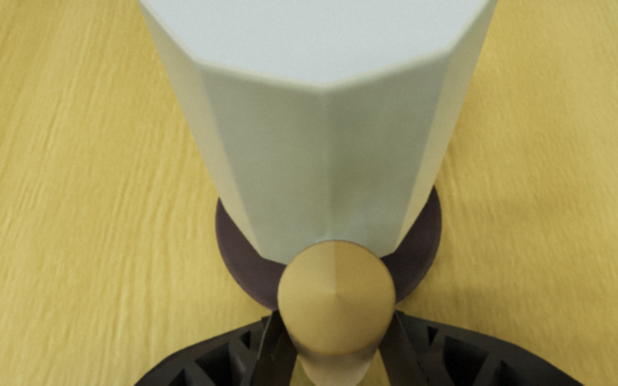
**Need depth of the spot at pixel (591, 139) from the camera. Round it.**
The depth is 9 in.

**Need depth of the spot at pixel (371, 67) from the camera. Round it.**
The depth is 4 in.

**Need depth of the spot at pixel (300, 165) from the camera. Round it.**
The depth is 4 in.

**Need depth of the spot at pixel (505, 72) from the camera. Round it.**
The depth is 10 in.

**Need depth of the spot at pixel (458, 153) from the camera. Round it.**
The depth is 9 in.

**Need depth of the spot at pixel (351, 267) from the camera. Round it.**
The depth is 4 in.

